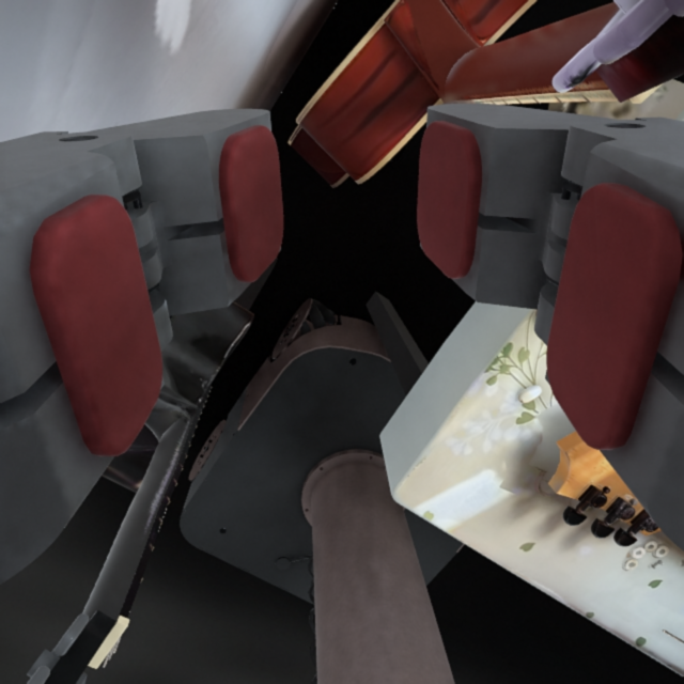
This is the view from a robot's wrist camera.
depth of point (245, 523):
962 millimetres.
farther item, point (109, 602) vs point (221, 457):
Point (221, 457).
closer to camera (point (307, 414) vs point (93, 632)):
Point (93, 632).
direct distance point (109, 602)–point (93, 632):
39 millimetres.
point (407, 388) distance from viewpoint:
681 millimetres.
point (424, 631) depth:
609 millimetres.
